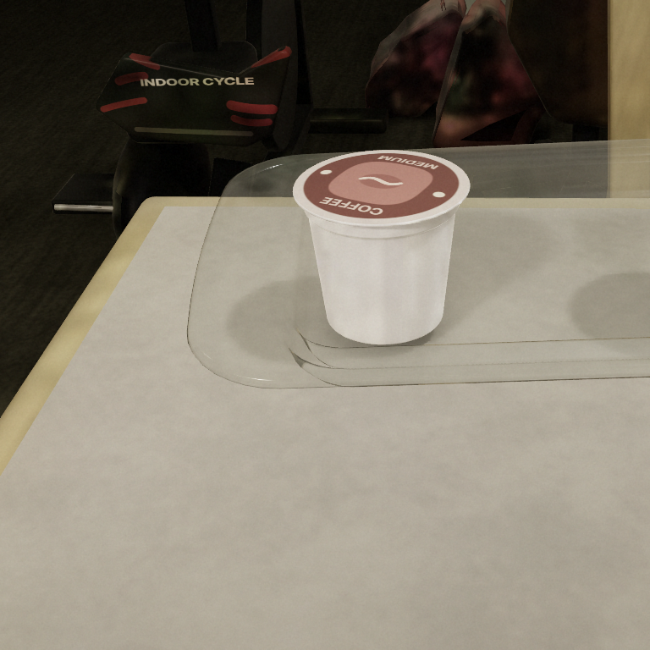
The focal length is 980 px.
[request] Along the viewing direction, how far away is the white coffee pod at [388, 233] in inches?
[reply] 10.4 inches
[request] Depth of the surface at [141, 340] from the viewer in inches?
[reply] 12.1 inches
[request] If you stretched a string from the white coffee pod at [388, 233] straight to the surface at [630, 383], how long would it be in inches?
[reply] 3.2 inches
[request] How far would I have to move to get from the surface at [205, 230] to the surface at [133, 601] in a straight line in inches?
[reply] 7.1 inches
